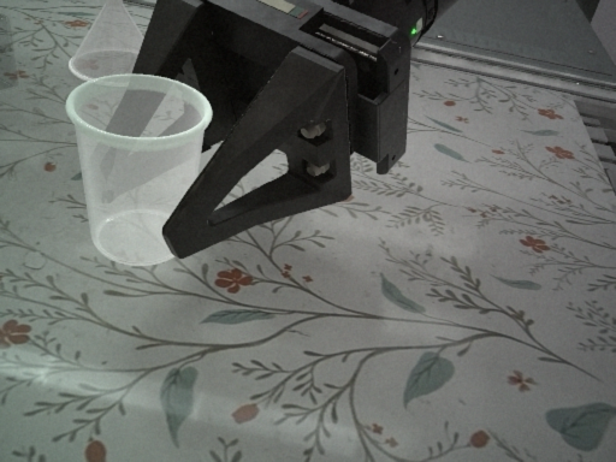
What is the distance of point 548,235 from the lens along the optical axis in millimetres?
337

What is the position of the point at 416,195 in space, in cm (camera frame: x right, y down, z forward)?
(6.1, -2.0, 35.0)

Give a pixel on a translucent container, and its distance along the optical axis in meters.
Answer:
(120,149), 0.184 meters

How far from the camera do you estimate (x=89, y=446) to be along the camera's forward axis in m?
0.20

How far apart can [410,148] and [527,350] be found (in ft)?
0.56

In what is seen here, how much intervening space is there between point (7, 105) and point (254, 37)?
0.682ft

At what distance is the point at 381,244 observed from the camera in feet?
1.01

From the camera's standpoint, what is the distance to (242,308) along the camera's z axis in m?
0.26

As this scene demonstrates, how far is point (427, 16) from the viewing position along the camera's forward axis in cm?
26.5

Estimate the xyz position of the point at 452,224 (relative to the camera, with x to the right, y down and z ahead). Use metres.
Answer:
(0.078, -0.004, 0.331)

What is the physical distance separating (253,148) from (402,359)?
0.11m

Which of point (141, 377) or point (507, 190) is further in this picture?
point (507, 190)

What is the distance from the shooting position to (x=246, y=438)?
0.21 meters

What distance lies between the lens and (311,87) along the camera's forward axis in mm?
202

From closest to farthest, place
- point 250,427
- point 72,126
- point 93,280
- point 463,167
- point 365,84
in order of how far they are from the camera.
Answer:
point 250,427 < point 365,84 < point 93,280 < point 72,126 < point 463,167

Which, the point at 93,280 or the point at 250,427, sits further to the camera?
the point at 93,280

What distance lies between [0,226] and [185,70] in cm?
11.2

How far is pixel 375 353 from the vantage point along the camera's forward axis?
0.25m
